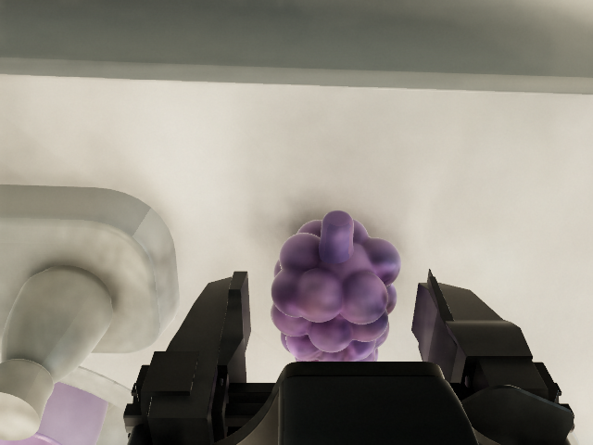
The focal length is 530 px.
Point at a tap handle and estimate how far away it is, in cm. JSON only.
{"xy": [65, 304], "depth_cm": 14.9}
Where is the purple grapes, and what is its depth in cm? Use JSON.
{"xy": [313, 273], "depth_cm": 14.6}
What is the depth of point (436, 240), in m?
0.177
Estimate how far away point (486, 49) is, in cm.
20.9
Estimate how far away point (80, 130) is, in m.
0.157
